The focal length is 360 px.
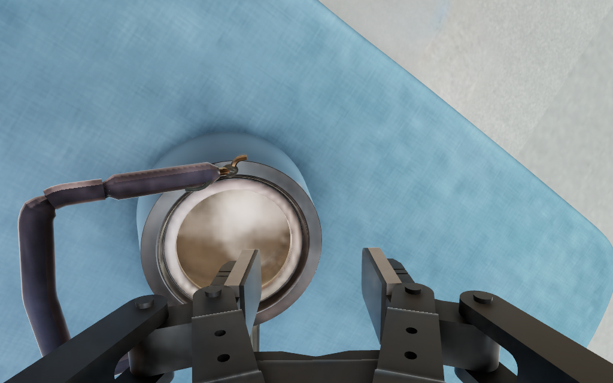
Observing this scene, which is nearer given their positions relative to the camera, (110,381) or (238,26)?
(110,381)

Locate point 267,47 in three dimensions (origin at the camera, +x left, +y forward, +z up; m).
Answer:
(0.022, 0.200, 0.079)

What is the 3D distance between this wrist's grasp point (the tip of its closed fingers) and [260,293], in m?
0.023

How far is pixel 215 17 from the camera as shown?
19.0 centimetres

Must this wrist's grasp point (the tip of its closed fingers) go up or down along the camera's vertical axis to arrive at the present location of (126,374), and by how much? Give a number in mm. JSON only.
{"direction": "down", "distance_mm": 18}

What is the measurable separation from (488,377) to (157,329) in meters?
0.092

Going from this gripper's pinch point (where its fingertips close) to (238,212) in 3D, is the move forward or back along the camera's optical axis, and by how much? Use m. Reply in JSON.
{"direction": "forward", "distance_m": 0.057}

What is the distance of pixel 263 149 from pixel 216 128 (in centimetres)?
3.6

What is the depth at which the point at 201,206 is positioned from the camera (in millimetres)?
202

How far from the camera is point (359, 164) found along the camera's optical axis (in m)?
0.228

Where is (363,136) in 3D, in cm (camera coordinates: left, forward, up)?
(-3.5, 22.5, 3.4)

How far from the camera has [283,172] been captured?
0.160 meters

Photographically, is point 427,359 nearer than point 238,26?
Yes

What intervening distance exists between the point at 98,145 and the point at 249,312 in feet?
0.409

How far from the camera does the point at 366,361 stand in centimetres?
8.0

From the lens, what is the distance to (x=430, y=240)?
25.5 cm

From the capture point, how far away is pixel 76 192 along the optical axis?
0.122m

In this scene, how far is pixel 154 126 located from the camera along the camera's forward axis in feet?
0.630

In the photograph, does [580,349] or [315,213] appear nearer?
[580,349]

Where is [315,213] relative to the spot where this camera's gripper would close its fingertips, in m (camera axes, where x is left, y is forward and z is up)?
(-0.002, 0.017, 0.024)

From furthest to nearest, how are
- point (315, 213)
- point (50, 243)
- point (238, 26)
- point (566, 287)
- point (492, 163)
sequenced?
point (566, 287) → point (492, 163) → point (238, 26) → point (315, 213) → point (50, 243)

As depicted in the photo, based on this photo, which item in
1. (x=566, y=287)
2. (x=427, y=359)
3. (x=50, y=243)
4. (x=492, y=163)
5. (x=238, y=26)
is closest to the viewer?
(x=427, y=359)

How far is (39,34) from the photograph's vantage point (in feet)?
0.561

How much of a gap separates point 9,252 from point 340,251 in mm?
181

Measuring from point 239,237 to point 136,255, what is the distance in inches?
2.24

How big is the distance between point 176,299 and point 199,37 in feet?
0.430

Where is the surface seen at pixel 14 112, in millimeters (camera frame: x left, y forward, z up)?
(140, 174, 38)
